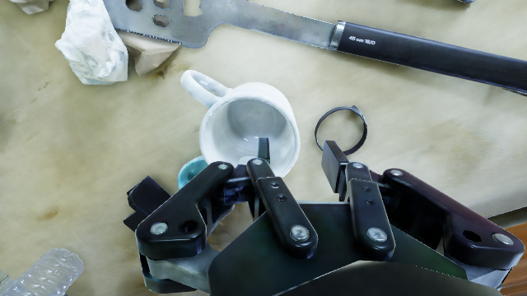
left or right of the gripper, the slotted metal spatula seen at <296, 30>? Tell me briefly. Right, that's it.
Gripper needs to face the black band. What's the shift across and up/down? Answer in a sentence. Move the gripper 80 millimeters right and 2 millimeters up.
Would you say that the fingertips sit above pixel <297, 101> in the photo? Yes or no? No.
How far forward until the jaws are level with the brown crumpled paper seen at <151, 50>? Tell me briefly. Roughly 109 millimeters.
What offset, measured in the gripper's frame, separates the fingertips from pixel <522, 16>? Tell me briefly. 227 millimeters right, 94 millimeters up and 100 millimeters forward, gripper frame.
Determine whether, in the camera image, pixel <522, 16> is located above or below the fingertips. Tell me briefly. Pixel <522, 16> appears above the fingertips in the camera image.
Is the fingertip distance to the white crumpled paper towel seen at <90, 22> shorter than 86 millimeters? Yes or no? No
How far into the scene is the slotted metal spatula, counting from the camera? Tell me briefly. Estimated at 244 millimeters.
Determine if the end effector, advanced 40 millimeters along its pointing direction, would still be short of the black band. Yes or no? Yes
